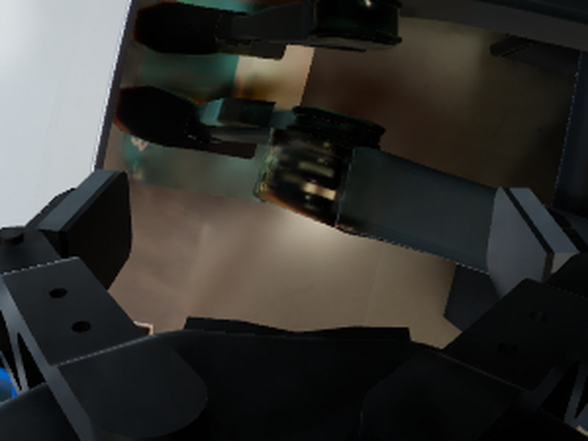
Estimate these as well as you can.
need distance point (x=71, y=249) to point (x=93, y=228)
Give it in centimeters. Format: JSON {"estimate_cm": 1.2}
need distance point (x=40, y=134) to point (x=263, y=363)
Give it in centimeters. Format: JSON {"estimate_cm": 32.6}
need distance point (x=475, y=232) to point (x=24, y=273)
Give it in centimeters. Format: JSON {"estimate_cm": 52.9}
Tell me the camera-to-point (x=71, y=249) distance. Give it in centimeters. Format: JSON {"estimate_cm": 11.2}
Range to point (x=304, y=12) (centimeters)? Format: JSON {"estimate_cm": 65.0}
